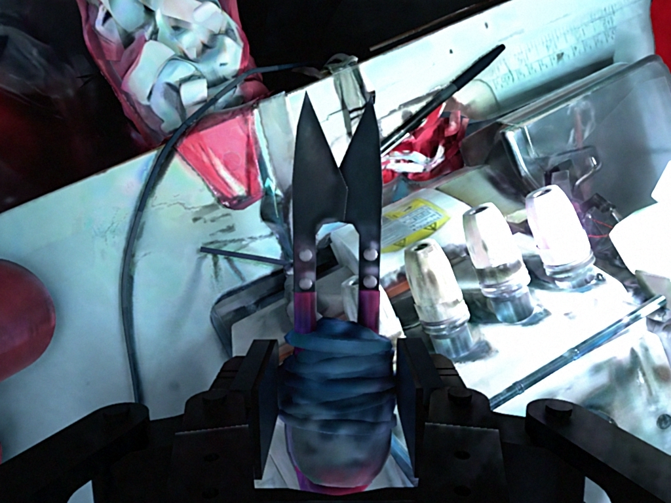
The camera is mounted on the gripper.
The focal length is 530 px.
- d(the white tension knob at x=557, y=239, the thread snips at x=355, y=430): 132 mm
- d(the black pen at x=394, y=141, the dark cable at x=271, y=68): 123 mm
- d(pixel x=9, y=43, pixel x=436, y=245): 580 mm
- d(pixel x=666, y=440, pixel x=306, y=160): 205 mm
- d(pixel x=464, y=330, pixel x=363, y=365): 93 mm
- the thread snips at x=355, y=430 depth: 148 mm
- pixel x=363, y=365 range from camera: 148 mm
